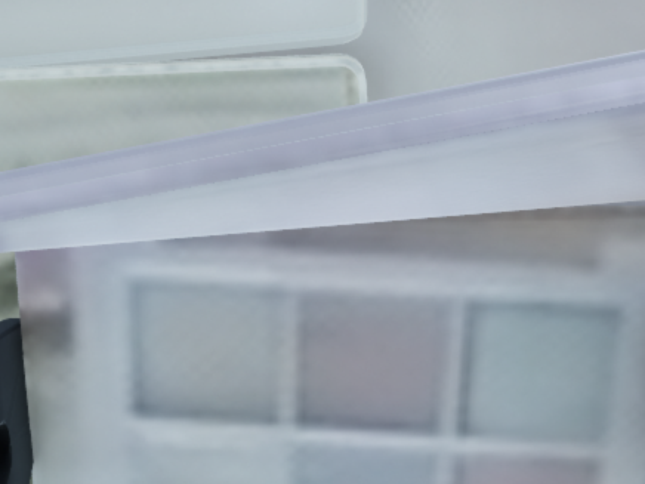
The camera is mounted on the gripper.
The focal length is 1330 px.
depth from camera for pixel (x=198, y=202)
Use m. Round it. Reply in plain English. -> Approximately 0.09 metres.
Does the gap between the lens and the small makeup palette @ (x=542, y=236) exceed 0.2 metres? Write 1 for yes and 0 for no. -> 0
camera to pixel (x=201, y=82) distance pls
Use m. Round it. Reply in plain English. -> It's 0.22 metres away.
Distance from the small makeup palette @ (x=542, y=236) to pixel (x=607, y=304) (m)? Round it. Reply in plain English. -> Around 0.01 metres.
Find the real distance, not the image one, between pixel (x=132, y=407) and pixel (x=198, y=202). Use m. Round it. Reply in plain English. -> roughly 0.07 metres
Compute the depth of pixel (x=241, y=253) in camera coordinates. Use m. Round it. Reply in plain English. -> About 0.15 metres from the camera.
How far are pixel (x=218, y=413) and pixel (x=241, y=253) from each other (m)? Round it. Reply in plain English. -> Roughly 0.02 metres in a straight line.
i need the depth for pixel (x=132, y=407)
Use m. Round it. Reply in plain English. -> Looks like 0.16 metres.
